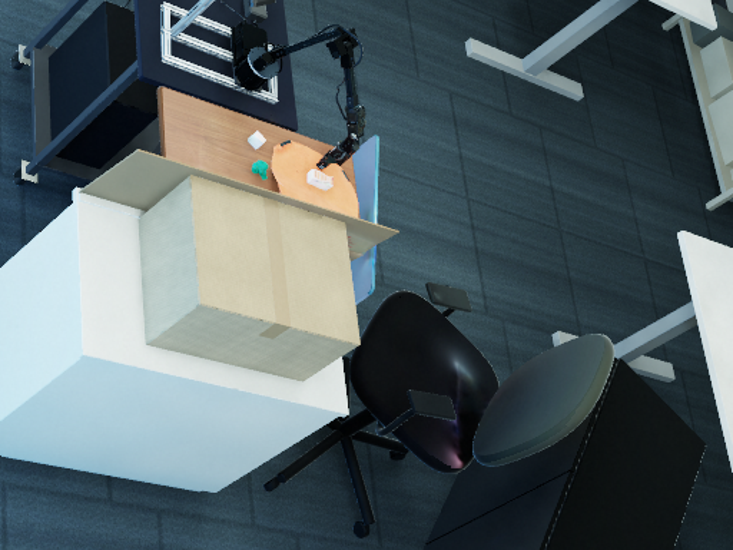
Find the depth of pixel <93, 186>. Answer in m. Answer in JSON.
=> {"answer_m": 4.3}
What's the 3D distance the large cardboard box at <245, 271> to pixel <148, 434> in m? Answer in JSON.
=> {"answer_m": 0.6}
From where this photo was taken, how far away is pixel <510, 493> in m? Answer in JSON.
=> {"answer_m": 5.3}
is the camera less than 6m away from the large cardboard box at <245, 271>
Answer in JSON.
=> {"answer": true}
the depth at pixel <400, 297> in m? Answer in JSON.
=> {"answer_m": 5.3}
Report the depth value at pixel <148, 434>. Answer in m. Answer in JSON.
=> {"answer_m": 4.6}
What's the distance to pixel <656, 441> from the camera position in m? Answer in JSON.
=> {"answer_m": 5.4}
